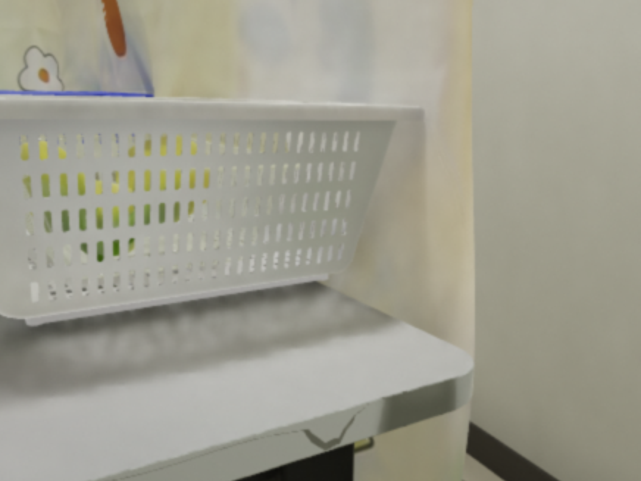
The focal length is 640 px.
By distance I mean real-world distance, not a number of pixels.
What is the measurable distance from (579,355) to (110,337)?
3.675 feet

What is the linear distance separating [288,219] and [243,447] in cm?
15.9

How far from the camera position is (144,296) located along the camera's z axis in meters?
0.33

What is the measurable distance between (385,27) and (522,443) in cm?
122.8

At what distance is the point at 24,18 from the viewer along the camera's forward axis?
105.7cm

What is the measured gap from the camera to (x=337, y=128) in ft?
1.14

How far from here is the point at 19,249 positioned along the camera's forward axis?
291 mm

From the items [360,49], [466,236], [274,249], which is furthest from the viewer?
[360,49]

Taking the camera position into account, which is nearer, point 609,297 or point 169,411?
point 169,411

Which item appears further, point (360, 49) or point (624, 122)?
point (624, 122)

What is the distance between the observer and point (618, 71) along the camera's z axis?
3.613ft

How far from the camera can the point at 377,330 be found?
12.49 inches

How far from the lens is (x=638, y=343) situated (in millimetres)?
1106

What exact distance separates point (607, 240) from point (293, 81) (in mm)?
846

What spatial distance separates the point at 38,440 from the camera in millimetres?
217

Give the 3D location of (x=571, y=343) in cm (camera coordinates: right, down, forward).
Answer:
(50.2, 20.6, 124.8)

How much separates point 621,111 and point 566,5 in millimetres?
242

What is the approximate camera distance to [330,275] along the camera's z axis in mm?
423

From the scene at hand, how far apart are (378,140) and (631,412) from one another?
3.308ft

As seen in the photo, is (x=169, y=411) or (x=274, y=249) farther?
(x=274, y=249)

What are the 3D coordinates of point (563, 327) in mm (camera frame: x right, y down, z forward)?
(492, 175, 1262)

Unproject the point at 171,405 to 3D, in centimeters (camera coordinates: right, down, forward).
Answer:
(-5.5, 6.1, 24.1)

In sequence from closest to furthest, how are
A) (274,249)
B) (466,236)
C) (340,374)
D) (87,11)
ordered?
(340,374) → (466,236) → (274,249) → (87,11)
